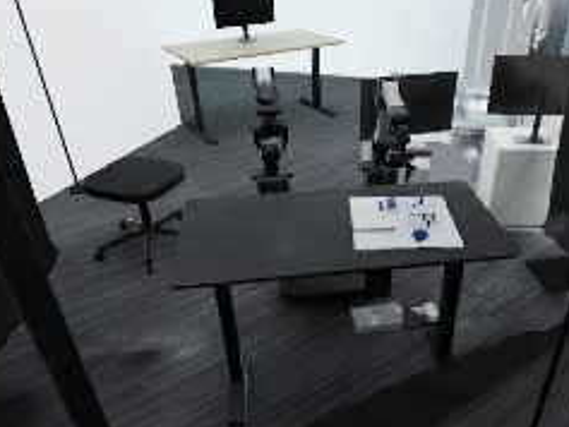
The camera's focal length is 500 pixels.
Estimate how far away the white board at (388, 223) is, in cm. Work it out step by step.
Real size ≈ 38.2 cm
Edge pixels: (352, 223), (453, 223)
Size in pixels = 453 - 352 = 101 px
Distance = focal length * real size / size in pixels = 500 * 38.2 / 101 = 189.1 cm
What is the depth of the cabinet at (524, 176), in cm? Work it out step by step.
Real size ≈ 45.7 cm
Edge pixels: (480, 170), (551, 181)
Size in pixels = sqrt((551 - 480)^2 + (181 - 170)^2) = 72 px
Distance = focal length * real size / size in pixels = 500 * 45.7 / 72 = 317.4 cm
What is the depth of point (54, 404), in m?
2.124
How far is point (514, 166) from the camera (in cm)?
310.5
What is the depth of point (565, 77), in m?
2.940
